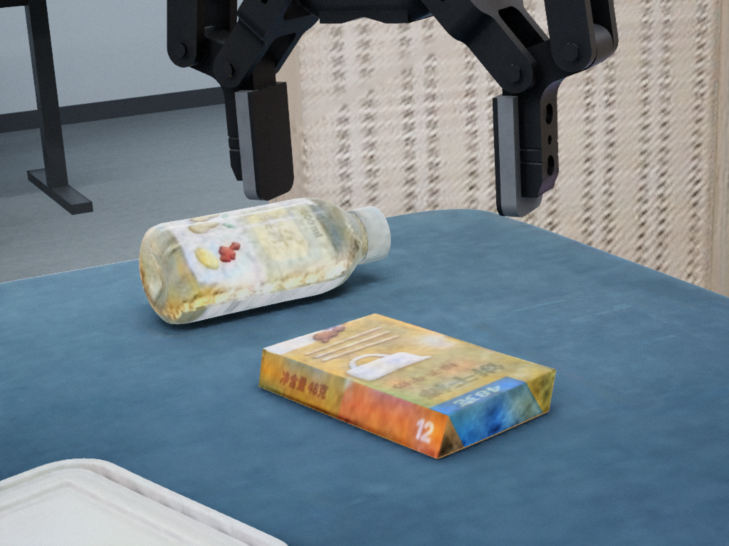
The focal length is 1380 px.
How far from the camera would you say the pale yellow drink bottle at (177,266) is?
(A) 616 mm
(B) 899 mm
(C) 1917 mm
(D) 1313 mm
(B)

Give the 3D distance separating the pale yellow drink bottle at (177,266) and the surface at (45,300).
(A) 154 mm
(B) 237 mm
(A)

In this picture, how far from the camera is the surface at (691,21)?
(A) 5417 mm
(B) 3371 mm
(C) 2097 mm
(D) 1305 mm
(D)

